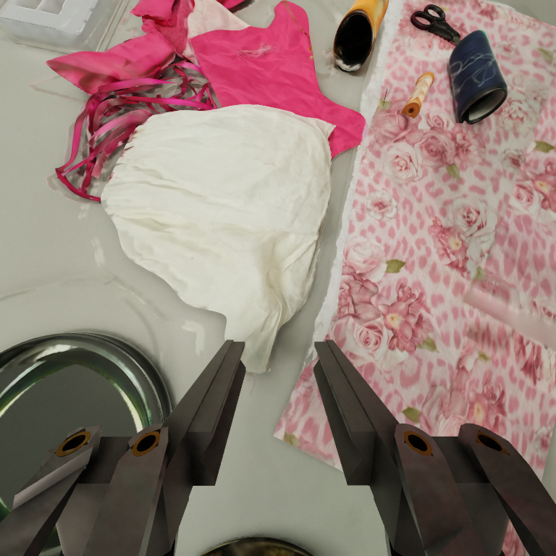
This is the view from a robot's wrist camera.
How far from the white cloth located at (194, 219) is the black handled scissors located at (439, 29)? In centimeters, please. Just the number. Answer: 44.3
What distance separates the large orange cylinder located at (364, 12) from the camera? In centimeters, please. Just the number. Answer: 18.9
How far away does the dark navy cylinder located at (475, 56) sit from the point where this was shot? In centimeters, please. Just the number. Answer: 20.6
